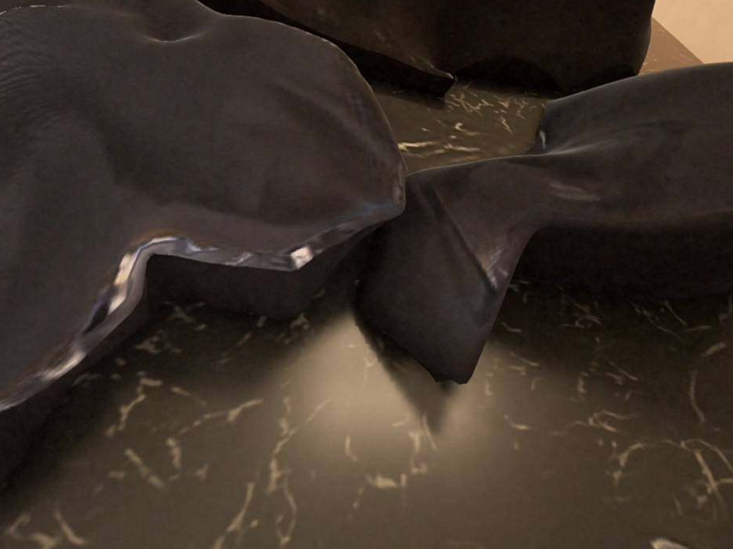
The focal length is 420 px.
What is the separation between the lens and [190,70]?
281mm

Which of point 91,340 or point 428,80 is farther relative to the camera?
point 428,80

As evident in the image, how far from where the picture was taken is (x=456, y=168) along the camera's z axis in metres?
0.285

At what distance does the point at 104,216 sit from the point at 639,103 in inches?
14.40

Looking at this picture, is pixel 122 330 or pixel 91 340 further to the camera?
pixel 122 330

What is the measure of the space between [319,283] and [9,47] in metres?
0.255

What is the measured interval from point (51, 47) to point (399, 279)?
27.7 cm

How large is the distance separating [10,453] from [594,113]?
436 mm

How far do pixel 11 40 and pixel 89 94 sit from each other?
7.9 centimetres

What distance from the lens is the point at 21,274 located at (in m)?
0.171

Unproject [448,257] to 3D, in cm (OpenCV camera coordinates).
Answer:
(4.6, -1.0, 23.9)

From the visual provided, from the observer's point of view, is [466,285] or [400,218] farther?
[400,218]

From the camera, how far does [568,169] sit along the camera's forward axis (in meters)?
0.252

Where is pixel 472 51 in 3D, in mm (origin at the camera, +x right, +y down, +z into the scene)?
(111, -234, 449)

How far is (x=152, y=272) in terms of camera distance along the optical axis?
7.59 inches

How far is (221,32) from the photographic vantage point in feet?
1.048

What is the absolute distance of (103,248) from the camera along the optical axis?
0.617 feet

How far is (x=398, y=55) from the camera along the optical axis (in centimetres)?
41.1

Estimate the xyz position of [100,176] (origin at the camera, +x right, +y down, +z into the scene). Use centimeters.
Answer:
(-13.8, -5.1, 21.3)

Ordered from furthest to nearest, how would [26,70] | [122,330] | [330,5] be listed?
[330,5], [26,70], [122,330]

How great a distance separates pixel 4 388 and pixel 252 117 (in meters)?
0.192

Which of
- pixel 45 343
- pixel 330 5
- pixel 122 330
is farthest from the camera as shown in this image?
pixel 330 5

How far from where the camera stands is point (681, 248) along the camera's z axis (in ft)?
0.768
